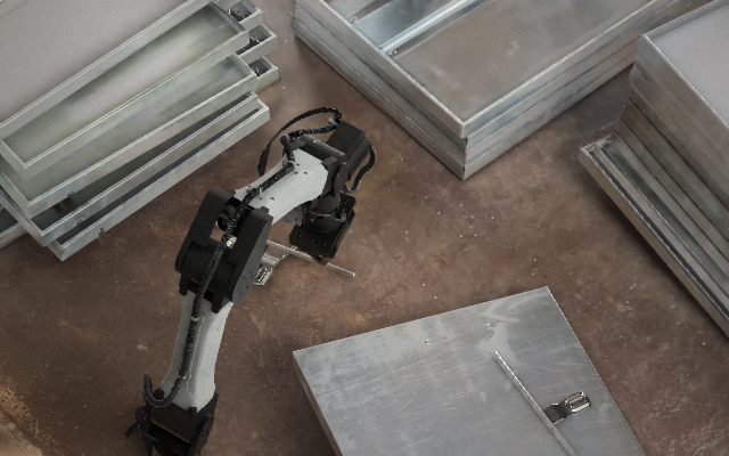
Tell me the distance from the viewpoint to the surface at (529, 348). Answer: About 2.94 m.
Tell me the distance from the viewpoint to the silver metal panel at (424, 385). Answer: About 2.86 m.
Tell me the distance from the viewpoint to the surface at (353, 315). Answer: About 3.01 m.
